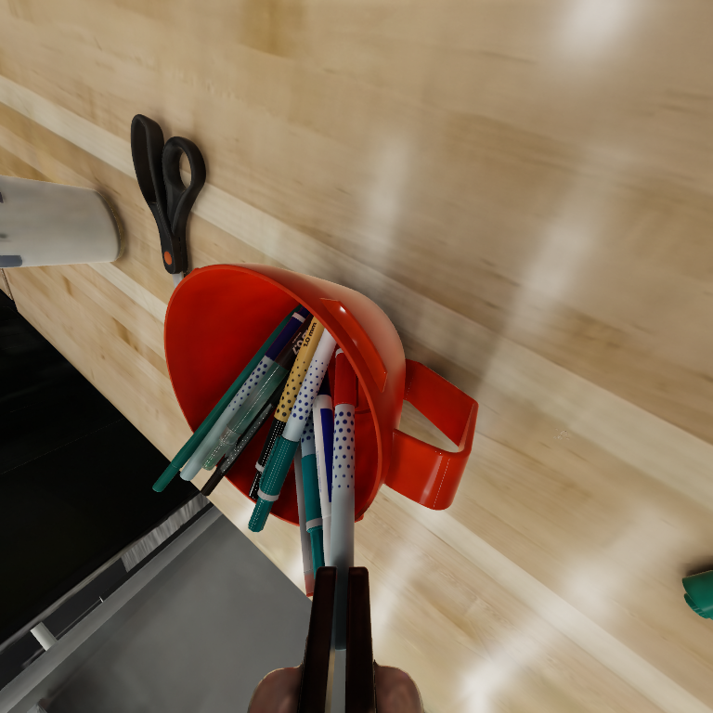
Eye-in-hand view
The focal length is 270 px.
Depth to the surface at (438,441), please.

182 millimetres

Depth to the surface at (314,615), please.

81 millimetres

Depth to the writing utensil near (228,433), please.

158 millimetres

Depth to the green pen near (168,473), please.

158 millimetres

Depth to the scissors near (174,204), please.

214 millimetres

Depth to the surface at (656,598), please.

148 millimetres

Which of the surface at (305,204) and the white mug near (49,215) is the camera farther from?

the white mug near (49,215)

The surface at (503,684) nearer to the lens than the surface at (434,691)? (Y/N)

Y

